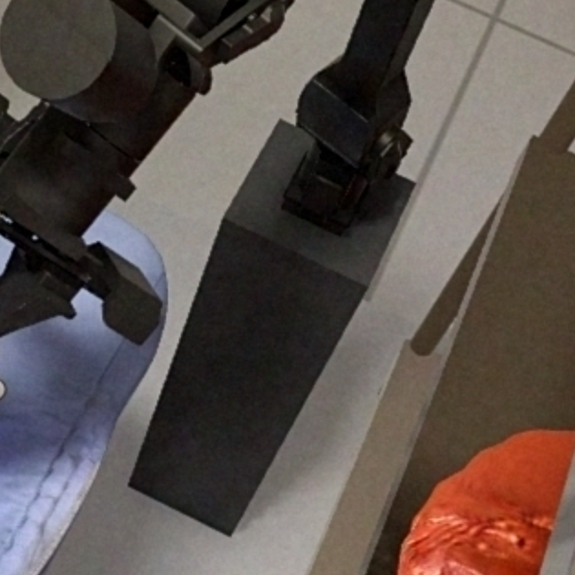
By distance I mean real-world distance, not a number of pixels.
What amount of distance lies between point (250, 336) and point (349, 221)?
0.162 metres

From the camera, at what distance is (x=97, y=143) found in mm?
636

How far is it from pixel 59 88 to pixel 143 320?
0.569 feet

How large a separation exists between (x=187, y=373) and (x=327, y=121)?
1.210ft

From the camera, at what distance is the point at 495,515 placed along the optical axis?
91.8cm

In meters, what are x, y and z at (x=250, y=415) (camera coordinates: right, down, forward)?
(-0.038, 0.132, 1.270)

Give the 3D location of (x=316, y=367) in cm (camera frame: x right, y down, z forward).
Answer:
(2.7, 7.7, 117.7)

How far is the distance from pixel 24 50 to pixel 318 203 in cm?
53.1

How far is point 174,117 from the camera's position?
0.654 meters

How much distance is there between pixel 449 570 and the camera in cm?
88.1

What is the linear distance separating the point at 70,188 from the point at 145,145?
0.045 m

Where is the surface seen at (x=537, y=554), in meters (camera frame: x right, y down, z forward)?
(0.182, 0.195, 0.904)

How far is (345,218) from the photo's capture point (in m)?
1.090

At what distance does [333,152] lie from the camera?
3.445 feet

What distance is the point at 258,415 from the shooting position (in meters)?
1.266

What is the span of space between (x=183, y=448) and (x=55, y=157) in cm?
76.6

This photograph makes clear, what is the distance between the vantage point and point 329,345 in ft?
3.766

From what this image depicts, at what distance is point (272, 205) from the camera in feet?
3.613
